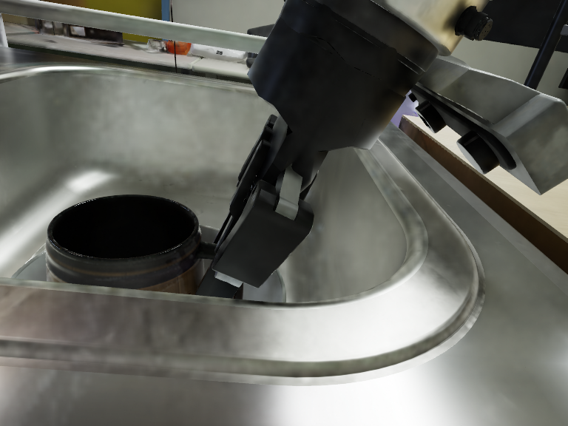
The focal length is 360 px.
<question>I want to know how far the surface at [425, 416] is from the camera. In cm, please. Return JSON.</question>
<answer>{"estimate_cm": 9.8}</answer>
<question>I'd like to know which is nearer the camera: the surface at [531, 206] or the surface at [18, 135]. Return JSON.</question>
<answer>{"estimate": "surface at [531, 206]"}</answer>
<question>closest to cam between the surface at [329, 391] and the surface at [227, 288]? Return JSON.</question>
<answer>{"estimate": "surface at [329, 391]"}</answer>
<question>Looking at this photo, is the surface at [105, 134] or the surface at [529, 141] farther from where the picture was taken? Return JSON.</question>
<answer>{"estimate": "surface at [105, 134]"}</answer>
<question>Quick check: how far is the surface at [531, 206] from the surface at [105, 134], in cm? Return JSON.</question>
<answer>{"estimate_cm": 48.9}</answer>
